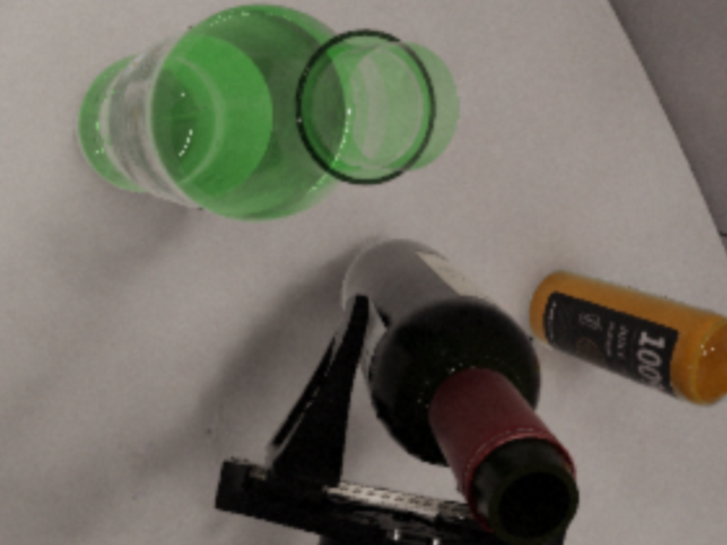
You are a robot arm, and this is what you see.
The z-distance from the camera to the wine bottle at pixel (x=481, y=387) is 8.8 in.
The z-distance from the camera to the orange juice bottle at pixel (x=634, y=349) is 16.2 in.
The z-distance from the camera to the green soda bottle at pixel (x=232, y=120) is 7.0 in.
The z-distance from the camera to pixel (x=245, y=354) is 15.9 in.
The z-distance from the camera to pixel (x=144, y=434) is 15.1 in.
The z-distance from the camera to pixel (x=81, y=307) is 14.1 in.
